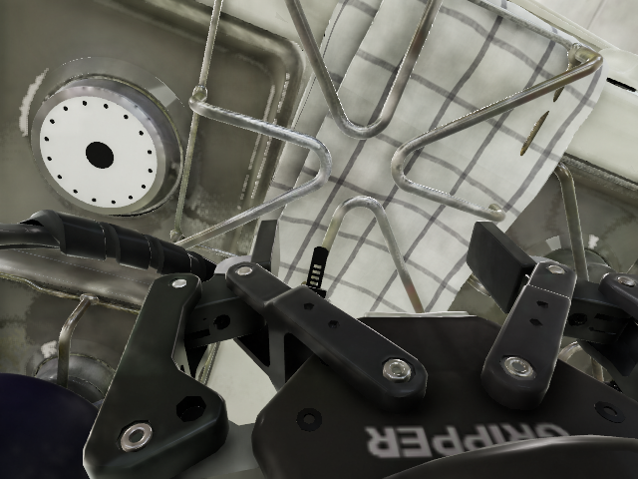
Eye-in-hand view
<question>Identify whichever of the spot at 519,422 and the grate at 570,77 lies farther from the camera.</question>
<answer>The grate at 570,77</answer>
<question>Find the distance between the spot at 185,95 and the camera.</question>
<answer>25.5 centimetres</answer>
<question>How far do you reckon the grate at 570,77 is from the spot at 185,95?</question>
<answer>23.6 centimetres</answer>
